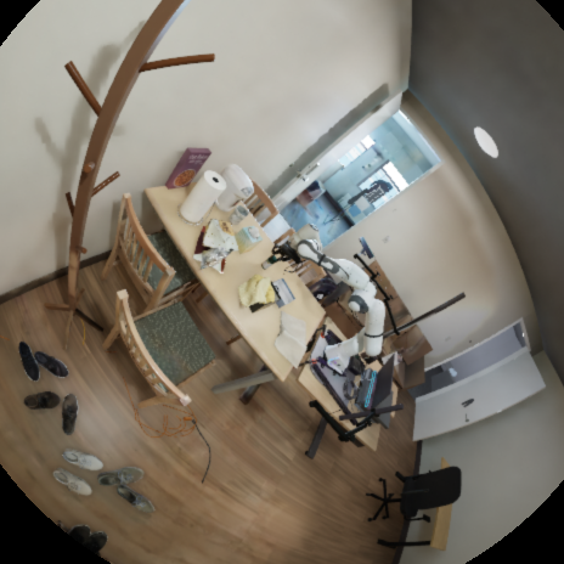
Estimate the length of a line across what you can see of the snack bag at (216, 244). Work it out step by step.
Real span ≈ 19.0 cm
Endpoints: (203, 243), (238, 246)
Span in the image = √((238 - 203)² + (246 - 243)²) = 35 px
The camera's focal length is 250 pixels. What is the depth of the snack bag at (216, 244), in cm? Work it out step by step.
Depth = focal length × real span / span in the image = 250 × 19.0 / 35 = 135.7 cm
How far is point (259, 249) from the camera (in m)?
1.654
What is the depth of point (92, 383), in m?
1.005
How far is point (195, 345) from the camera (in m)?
1.266
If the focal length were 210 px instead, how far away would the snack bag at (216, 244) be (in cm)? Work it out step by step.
Depth = focal length × real span / span in the image = 210 × 19.0 / 35 = 114.0 cm
